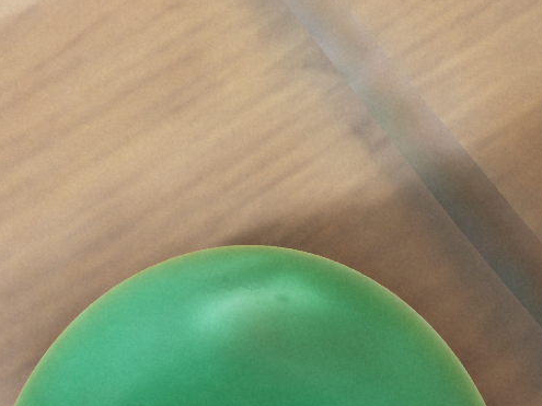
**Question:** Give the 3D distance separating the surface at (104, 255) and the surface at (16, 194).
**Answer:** approx. 3 cm

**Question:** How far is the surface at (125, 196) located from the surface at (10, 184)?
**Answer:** approx. 3 cm

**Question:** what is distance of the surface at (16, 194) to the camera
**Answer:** approx. 14 cm

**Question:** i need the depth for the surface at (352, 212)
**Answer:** approx. 15 cm

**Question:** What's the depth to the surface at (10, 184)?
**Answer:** approx. 14 cm

